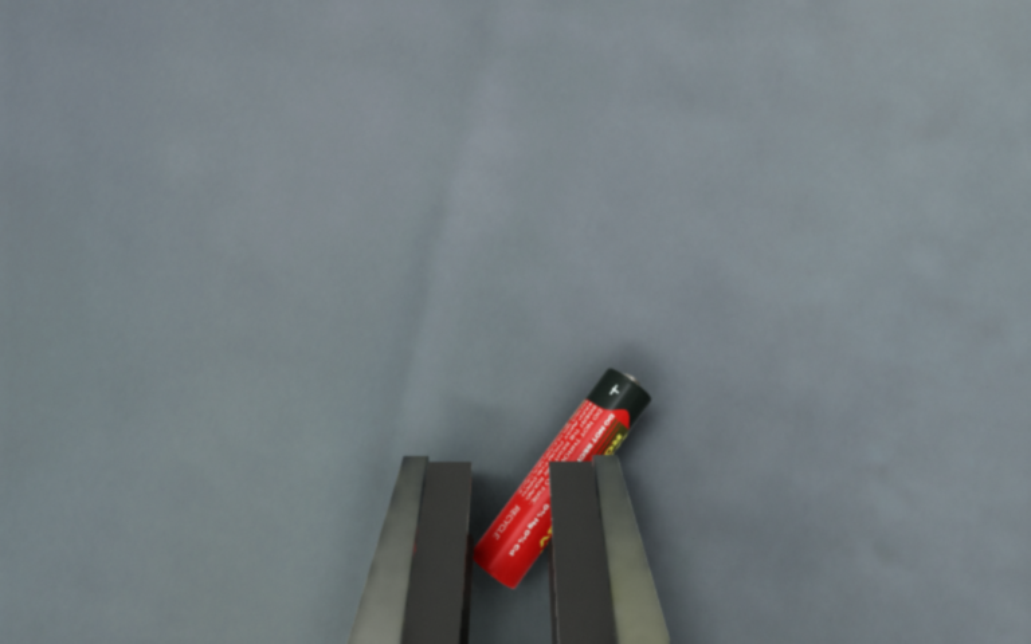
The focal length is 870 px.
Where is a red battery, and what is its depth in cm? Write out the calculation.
Location: (603, 416)
Edges: (490, 574), (633, 378)
Size in the image = √((633 − 490)² + (574 − 378)²) = 243 px
Real size ≈ 4.3 cm
Distance = focal length × real size ÷ size in the image = 870 × 4.3 ÷ 243 = 15.4 cm
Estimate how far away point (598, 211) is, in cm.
19.0
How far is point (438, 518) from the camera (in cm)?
13.9
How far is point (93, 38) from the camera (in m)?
0.215
